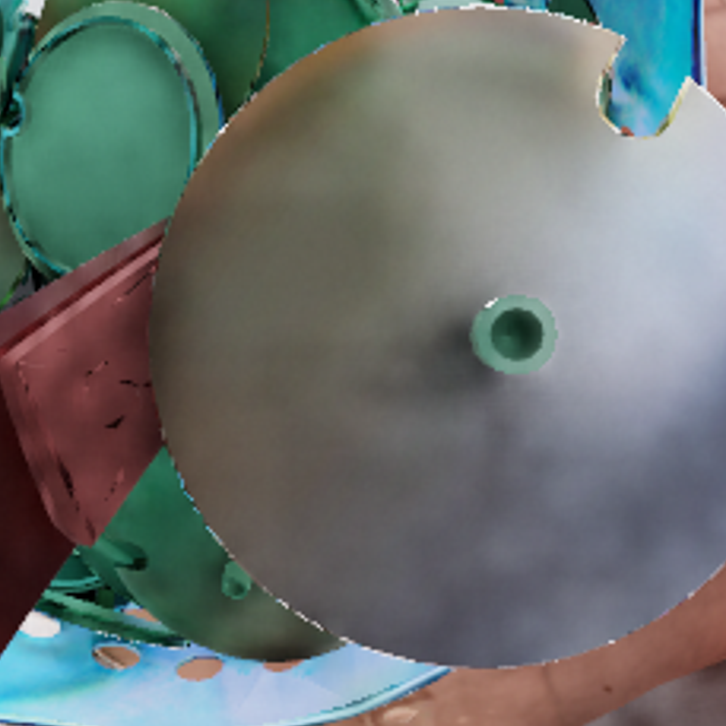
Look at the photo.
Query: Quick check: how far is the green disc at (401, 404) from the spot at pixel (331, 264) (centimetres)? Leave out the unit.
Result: 1.6
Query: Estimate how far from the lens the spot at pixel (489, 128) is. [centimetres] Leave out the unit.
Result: 5.7
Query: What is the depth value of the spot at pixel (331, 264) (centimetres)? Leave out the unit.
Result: 5.9
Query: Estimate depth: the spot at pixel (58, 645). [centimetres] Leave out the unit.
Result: 20.1
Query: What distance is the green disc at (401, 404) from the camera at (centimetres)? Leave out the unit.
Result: 5.9
